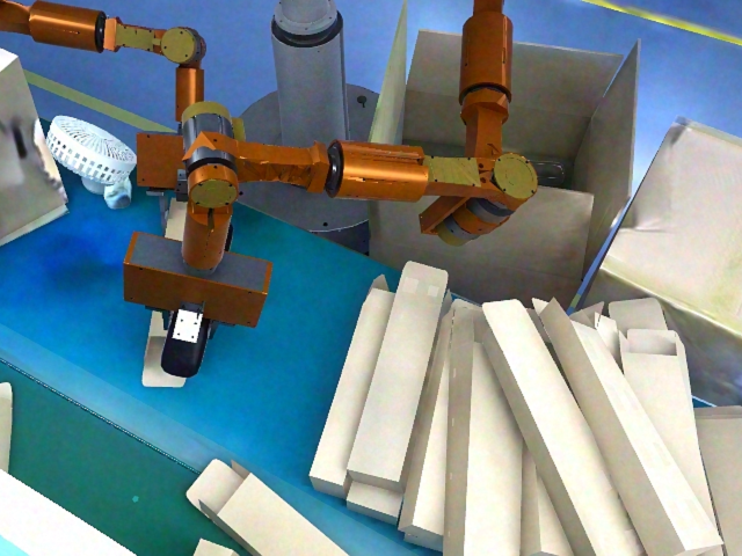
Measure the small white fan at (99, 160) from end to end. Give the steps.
True size ≈ 16.7 cm
Opposite edges: (51, 123), (132, 187)
Size in pixels = √((132 − 51)² + (187 − 123)²) = 103 px
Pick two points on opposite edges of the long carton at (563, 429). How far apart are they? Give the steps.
True size ≈ 6.9 cm
Opposite edges: (527, 446), (585, 420)
Size in pixels = √((585 − 527)² + (446 − 420)²) = 64 px
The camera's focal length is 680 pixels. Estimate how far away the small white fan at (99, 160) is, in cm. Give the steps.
Depth = focal length × true size / size in pixels = 680 × 16.7 / 103 = 110.3 cm
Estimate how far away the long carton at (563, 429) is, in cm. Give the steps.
Depth = focal length × true size / size in pixels = 680 × 6.9 / 64 = 73.3 cm
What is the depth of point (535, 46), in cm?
119.5
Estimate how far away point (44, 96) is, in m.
2.503
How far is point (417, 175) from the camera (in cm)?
69.5
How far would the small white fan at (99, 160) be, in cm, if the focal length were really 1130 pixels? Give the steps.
Depth = focal length × true size / size in pixels = 1130 × 16.7 / 103 = 183.2 cm
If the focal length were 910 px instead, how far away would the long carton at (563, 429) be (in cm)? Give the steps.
Depth = focal length × true size / size in pixels = 910 × 6.9 / 64 = 98.1 cm
